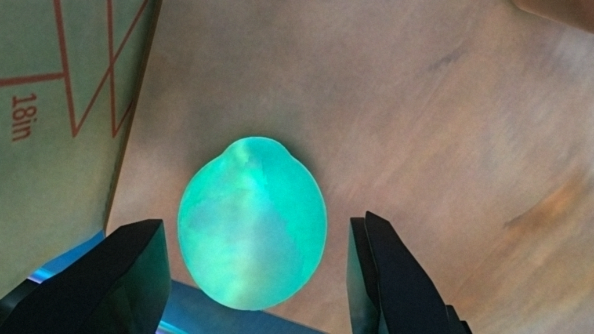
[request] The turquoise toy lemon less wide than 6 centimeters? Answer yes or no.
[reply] yes
